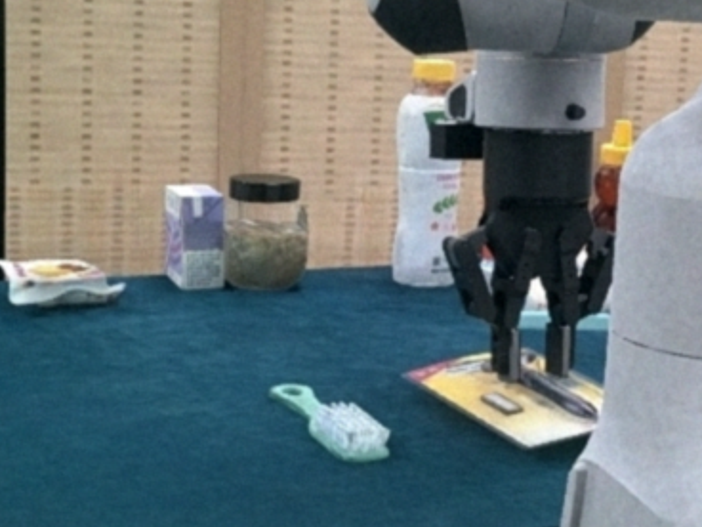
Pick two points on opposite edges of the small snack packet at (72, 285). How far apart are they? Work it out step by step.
Real span ≈ 9.5 cm
Edges: (9, 285), (125, 285)
Span in the image = 125 − 9 = 116 px
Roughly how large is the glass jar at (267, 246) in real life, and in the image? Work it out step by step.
Real span ≈ 7.8 cm
Edges: (267, 204), (267, 289)
Span in the image = 289 − 204 = 85 px
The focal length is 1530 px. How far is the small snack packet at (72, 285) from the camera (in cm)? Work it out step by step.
Depth = focal length × real span / span in the image = 1530 × 9.5 / 116 = 125.3 cm
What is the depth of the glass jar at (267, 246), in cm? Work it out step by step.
Depth = focal length × real span / span in the image = 1530 × 7.8 / 85 = 140.4 cm
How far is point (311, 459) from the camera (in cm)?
95.4
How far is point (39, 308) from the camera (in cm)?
129.5
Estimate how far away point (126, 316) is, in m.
1.288
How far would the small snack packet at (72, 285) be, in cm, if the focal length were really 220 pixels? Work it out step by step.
Depth = focal length × real span / span in the image = 220 × 9.5 / 116 = 18.0 cm
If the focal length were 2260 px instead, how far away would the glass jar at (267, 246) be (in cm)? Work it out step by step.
Depth = focal length × real span / span in the image = 2260 × 7.8 / 85 = 207.4 cm
